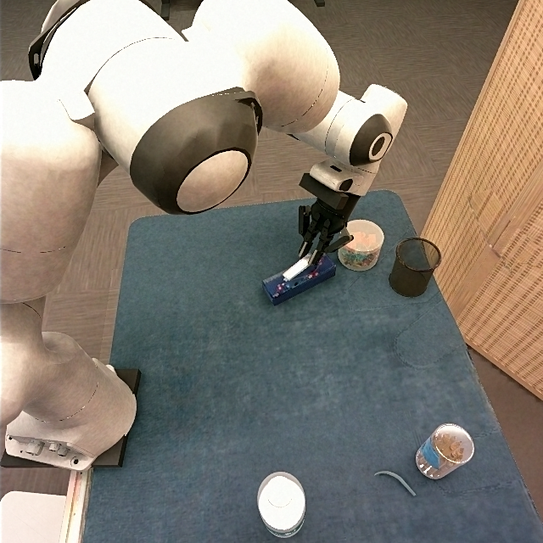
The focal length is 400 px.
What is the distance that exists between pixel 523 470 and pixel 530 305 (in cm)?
55.6

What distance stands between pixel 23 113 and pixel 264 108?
0.20 meters

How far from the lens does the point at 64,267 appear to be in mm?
387

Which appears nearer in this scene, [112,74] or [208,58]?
[112,74]

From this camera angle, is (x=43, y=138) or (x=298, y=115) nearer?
(x=43, y=138)

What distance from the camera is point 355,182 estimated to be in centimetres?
71.7

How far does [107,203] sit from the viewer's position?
2.18 metres

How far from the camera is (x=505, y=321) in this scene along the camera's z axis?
1.37 metres

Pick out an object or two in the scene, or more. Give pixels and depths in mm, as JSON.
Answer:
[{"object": "black mesh pen holder", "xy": [410, 274], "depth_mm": 821}]

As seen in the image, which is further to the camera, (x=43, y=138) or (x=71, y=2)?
(x=71, y=2)

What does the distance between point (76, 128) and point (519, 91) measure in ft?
4.02

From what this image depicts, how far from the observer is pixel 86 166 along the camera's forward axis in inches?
12.17

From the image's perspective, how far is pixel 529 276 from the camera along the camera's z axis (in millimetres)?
1193

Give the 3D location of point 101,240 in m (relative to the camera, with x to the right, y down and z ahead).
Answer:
(-0.850, -0.155, 2.018)

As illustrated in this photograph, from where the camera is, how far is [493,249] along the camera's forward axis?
4.045ft

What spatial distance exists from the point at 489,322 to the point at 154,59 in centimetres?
146.2

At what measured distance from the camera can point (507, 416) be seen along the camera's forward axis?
1.44 meters

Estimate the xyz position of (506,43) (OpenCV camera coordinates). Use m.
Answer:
(0.690, -0.670, 1.187)
